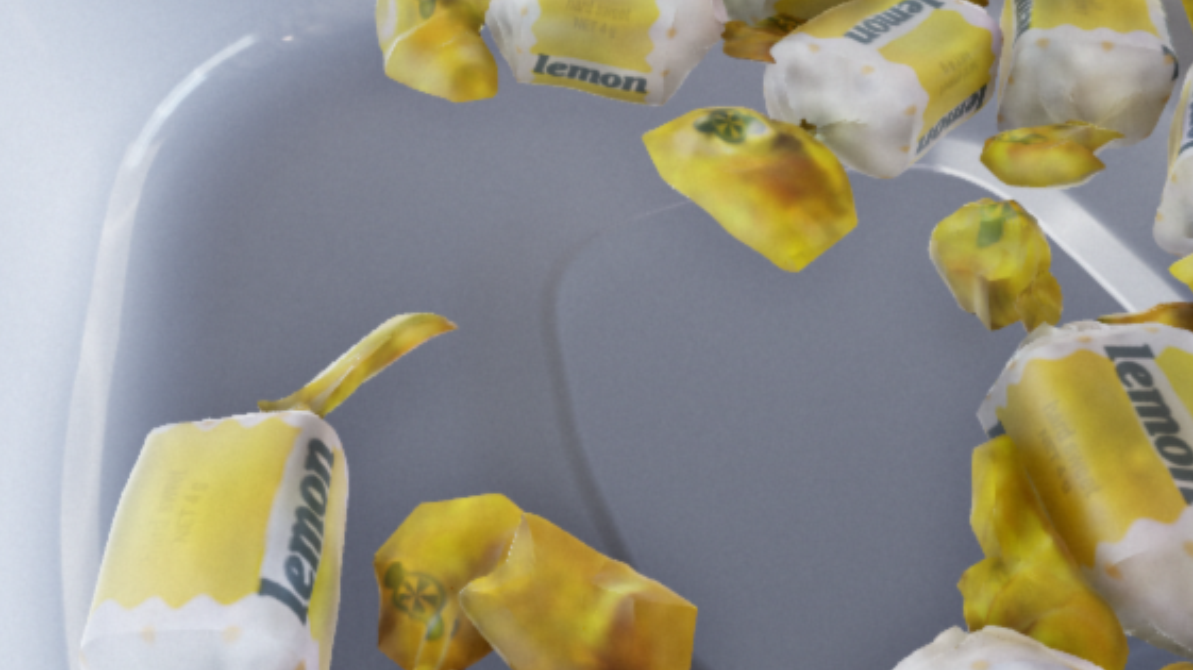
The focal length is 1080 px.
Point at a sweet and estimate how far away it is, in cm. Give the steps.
Location: (209, 513)
Edges: (115, 515), (339, 591)
Size in the image = sqrt((339 - 115)^2 + (591 - 515)^2) = 237 px
Actual size: about 1.5 cm
Distance from the camera = focal length * actual size / size in the image = 1080 * 1.5 / 237 = 6.8 cm
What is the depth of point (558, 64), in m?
0.118
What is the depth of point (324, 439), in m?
0.074
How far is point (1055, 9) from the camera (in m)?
0.111
